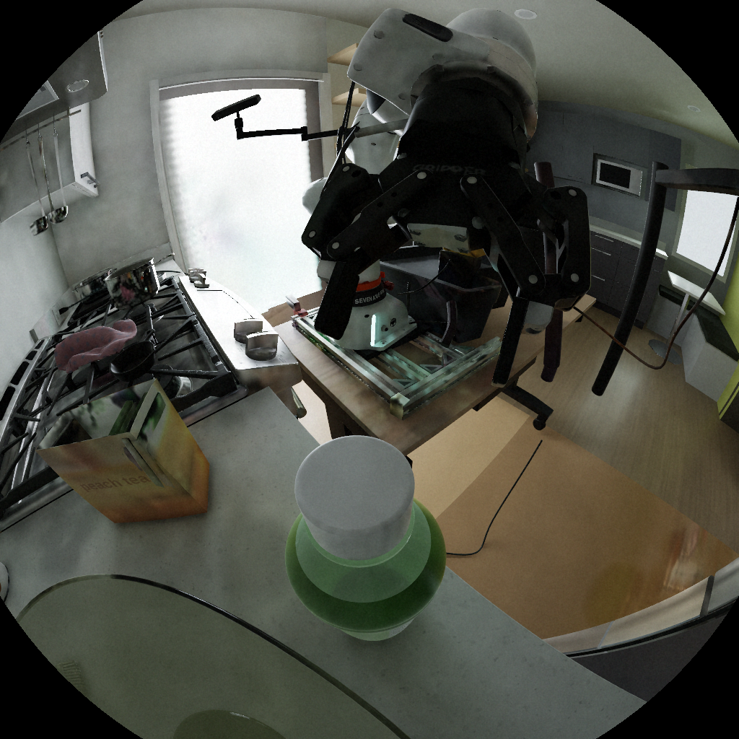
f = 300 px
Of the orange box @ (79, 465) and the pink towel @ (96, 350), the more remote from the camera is the pink towel.
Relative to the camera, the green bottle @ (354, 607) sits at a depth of 2.9 in.
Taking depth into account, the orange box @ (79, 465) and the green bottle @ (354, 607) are 10.4 in apart.
